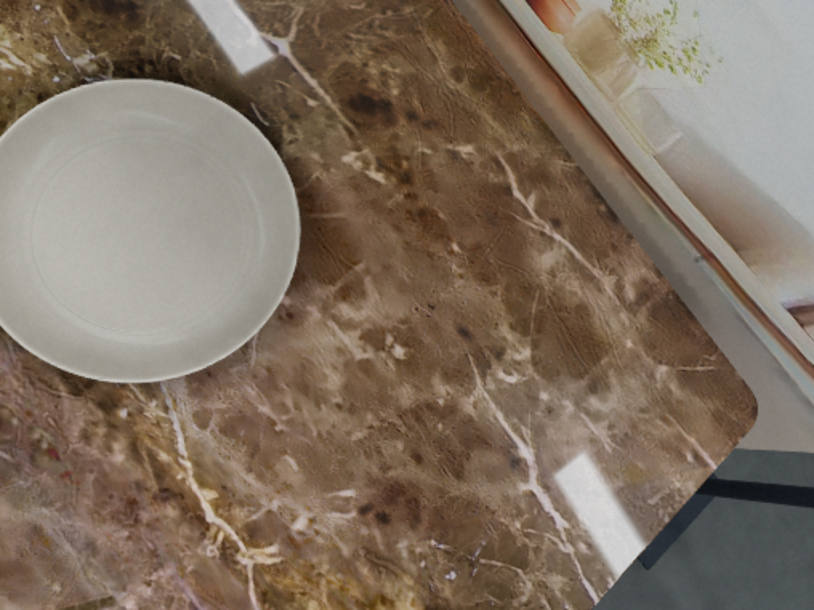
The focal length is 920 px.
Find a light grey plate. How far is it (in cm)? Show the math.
Location: (96, 264)
Edge pixels: (132, 78), (132, 382)
Size in the image = 382 − 78 = 304 px
Real size ≈ 25.1 cm
Depth = focal length × real size / size in the image = 920 × 25.1 / 304 = 76.0 cm
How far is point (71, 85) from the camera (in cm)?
78.0
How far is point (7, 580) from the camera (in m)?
0.690
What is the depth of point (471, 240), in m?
0.883
